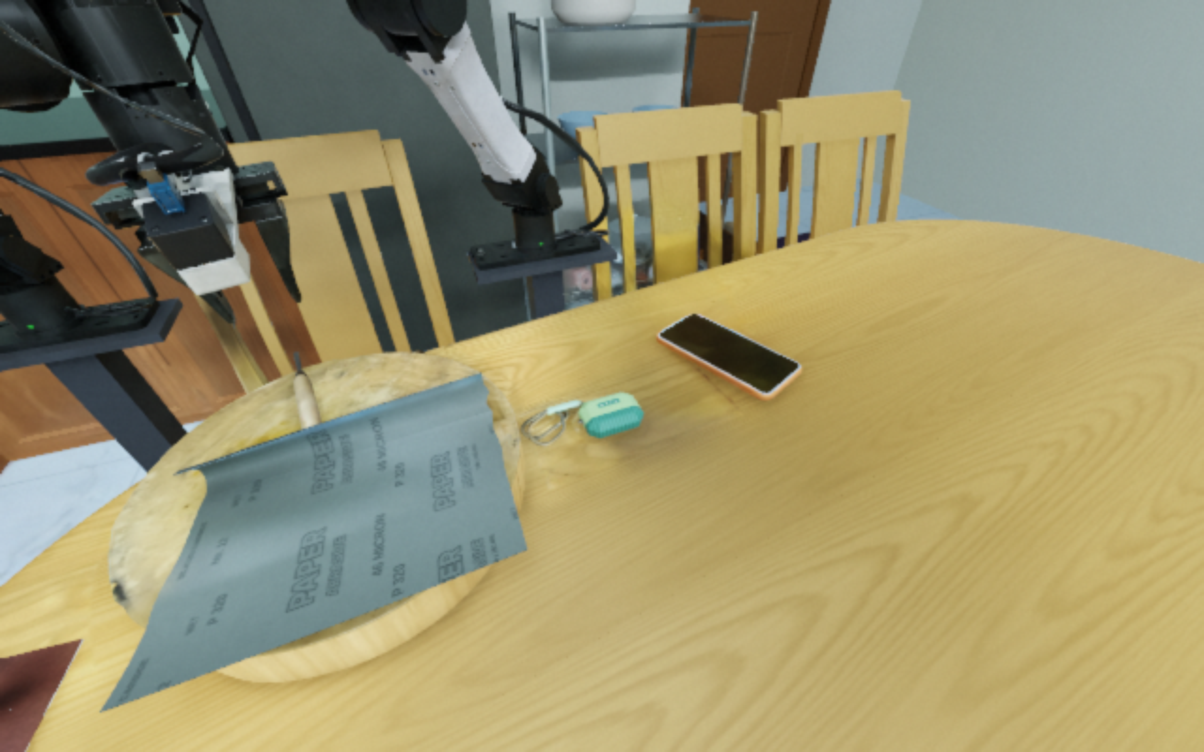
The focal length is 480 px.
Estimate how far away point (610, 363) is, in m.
0.58
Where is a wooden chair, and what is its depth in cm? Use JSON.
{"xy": [330, 277], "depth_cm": 85.7}
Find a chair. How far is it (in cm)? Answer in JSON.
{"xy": [877, 117], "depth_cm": 107.6}
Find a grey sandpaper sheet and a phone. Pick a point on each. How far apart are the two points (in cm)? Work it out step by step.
Grey sandpaper sheet: at (386, 474), depth: about 39.2 cm
Phone: at (760, 369), depth: about 55.3 cm
Gap in the image plane: about 36.8 cm
Depth gap = 55.3 - 39.2 = 16.1 cm
Distance = sqrt(gap in the image plane^2 + depth gap^2) = sqrt(36.8^2 + 16.1^2) = 40.2 cm
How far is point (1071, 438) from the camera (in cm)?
48.2
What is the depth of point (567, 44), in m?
1.81
